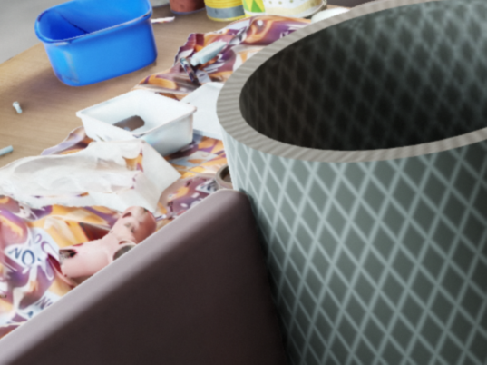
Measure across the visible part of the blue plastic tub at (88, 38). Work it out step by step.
Actual size ≈ 19.2 cm
Edge pixels: (46, 52), (151, 22)
Apparent size = √((151 - 46)² + (52 - 22)²) = 109 px
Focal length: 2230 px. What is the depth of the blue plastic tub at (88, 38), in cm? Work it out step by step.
Depth = focal length · actual size / apparent size = 2230 · 19.2 / 109 = 392.8 cm
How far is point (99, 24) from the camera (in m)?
4.062
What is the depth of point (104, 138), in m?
3.613
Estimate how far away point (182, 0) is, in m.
4.127
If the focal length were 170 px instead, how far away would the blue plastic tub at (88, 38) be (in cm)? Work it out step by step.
Depth = focal length · actual size / apparent size = 170 · 19.2 / 109 = 29.9 cm
